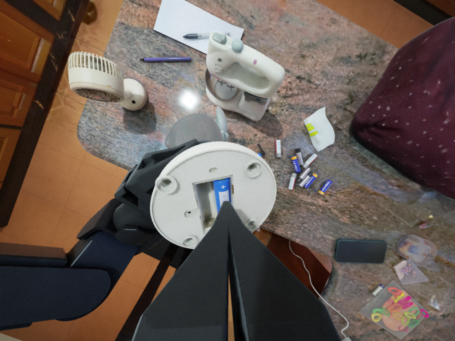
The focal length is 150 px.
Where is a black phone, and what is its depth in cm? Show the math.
Location: (347, 254)
Edge pixels: (334, 250), (386, 252)
Size in pixels = sqrt((386 - 334)^2 + (252 - 250)^2) = 52 px
Real size ≈ 16.6 cm
Depth = focal length * real size / size in pixels = 150 * 16.6 / 52 = 47.9 cm
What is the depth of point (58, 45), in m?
1.110
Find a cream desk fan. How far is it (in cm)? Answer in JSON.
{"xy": [107, 90], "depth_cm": 28.4}
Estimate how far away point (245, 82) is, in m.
0.292
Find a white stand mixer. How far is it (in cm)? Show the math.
Location: (257, 74)
Edge pixels: (206, 59), (271, 97)
Size in pixels = sqrt((271 - 206)^2 + (97 - 59)^2) = 75 px
Real size ≈ 13.8 cm
Depth = focal length * real size / size in pixels = 150 * 13.8 / 75 = 27.6 cm
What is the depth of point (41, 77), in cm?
110.3
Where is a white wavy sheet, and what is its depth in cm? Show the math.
Location: (320, 141)
Edge pixels: (314, 112), (327, 146)
Size in pixels = sqrt((327 - 314)^2 + (146 - 112)^2) = 36 px
Real size ≈ 10.5 cm
Depth = focal length * real size / size in pixels = 150 * 10.5 / 36 = 43.8 cm
